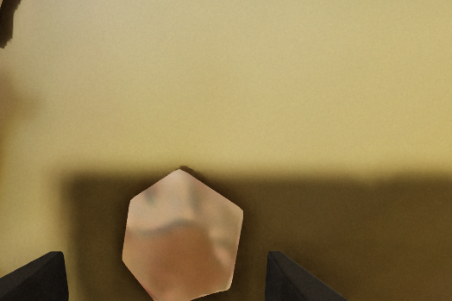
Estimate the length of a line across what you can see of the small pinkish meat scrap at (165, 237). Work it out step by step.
Physical size ≈ 2.7 cm
Endpoints: (126, 231), (237, 250)
Size in pixels = √((237 - 126)² + (250 - 231)²) = 113 px
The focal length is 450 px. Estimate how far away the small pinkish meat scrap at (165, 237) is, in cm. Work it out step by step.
Distance = focal length × physical size / size in pixels = 450 × 2.7 / 113 = 10.8 cm
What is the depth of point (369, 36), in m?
0.094
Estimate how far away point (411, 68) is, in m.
0.096
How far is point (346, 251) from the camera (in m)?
0.114
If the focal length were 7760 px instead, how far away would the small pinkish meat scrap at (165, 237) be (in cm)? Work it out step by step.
Distance = focal length × physical size / size in pixels = 7760 × 2.7 / 113 = 185.4 cm
